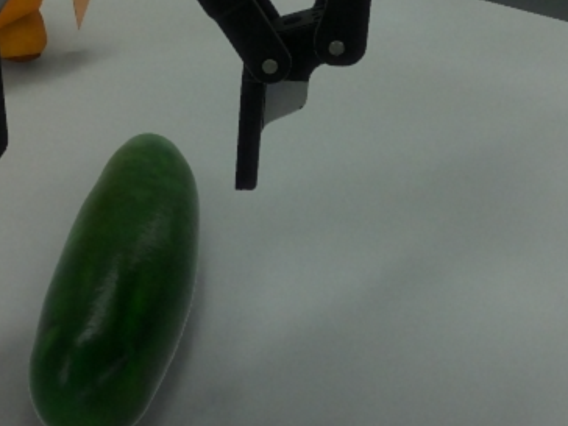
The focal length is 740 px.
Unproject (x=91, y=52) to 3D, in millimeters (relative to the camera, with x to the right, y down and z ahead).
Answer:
(-134, -112, 499)

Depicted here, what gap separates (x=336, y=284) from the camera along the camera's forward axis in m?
0.308

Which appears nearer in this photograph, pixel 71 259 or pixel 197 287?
pixel 71 259

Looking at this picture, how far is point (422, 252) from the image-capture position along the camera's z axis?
0.335 meters

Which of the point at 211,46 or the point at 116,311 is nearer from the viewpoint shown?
the point at 116,311

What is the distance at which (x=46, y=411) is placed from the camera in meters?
0.211

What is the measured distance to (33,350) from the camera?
0.725 feet

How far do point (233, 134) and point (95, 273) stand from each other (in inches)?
7.64

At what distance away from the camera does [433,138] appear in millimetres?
437

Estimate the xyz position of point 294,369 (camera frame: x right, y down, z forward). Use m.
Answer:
(0.003, 0.054, 0.265)

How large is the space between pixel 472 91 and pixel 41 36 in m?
0.291

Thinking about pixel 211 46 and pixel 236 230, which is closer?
pixel 236 230

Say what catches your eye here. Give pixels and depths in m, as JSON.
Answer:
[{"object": "green cucumber", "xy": [116, 344], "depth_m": 0.217}]

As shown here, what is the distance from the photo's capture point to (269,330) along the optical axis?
0.919 ft

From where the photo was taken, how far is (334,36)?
0.199 meters

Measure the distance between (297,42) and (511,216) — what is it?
202mm

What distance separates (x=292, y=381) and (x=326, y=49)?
0.118m

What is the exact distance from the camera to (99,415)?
211 millimetres
